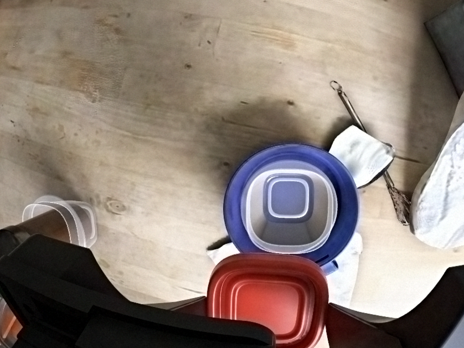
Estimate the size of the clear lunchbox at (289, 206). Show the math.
Real size ≈ 7.3 cm
Edge pixels: (240, 206), (337, 206)
Size in pixels = 337 − 240 = 97 px
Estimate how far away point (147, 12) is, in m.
0.26
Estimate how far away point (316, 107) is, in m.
0.27
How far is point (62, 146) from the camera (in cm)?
24.8
